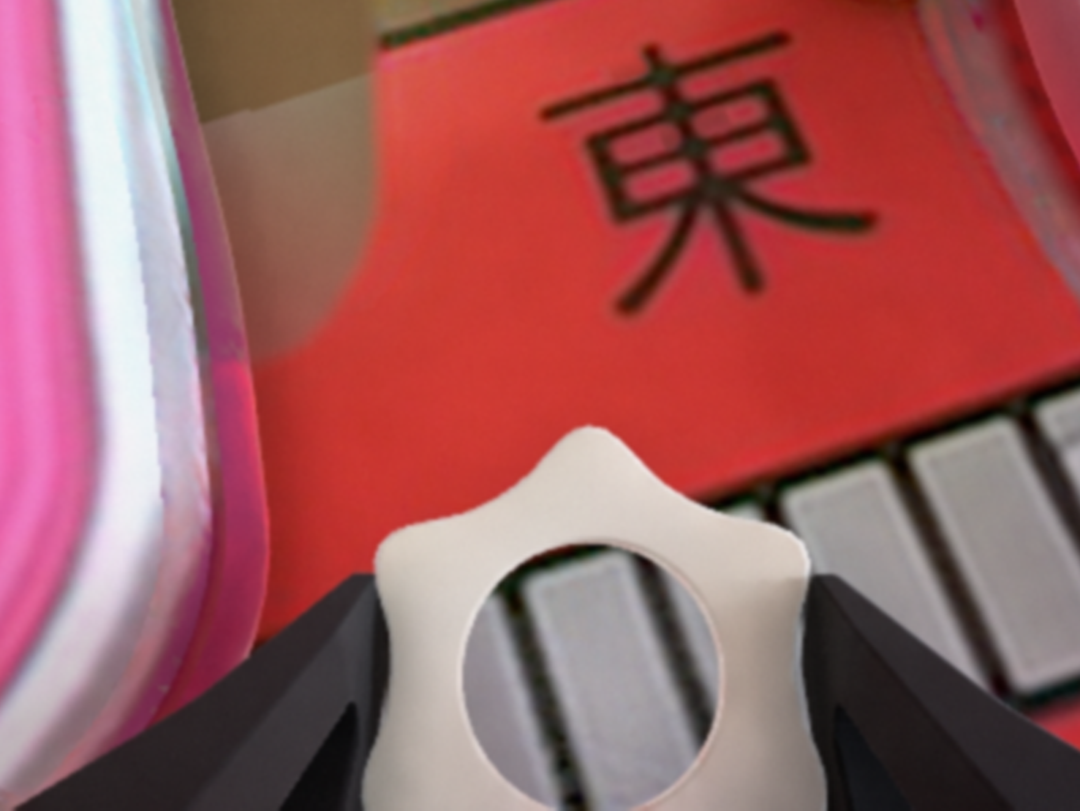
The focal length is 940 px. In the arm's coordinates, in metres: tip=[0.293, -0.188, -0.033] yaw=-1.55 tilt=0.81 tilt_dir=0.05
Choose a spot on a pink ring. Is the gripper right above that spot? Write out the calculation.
Pink ring: at (1054, 34)
Spot straight below the gripper: (601, 632)
Error right in the picture ≈ 0.079 m
Error up in the picture ≈ 0.099 m
Picture right, in the arm's axes = (cos(yaw), sin(yaw)) = (cos(-1.55), sin(-1.55)) = (0.021, -1.000)
Picture up, in the arm's axes = (-sin(yaw), cos(yaw)) = (1.000, 0.021)
Move = error right * picture right + error up * picture up = 0.079 * (0.021, -1.000) + 0.099 * (1.000, 0.021) = (0.101, -0.077) m
Target = tip + move = (0.293, -0.188) + (0.101, -0.077) = (0.394, -0.265) m
Distance to move = sqrt(0.101^2 + (-0.077)^2) = 0.127 m
Lined up (within 0.02 m)? 0.127 >= 0.02, so no
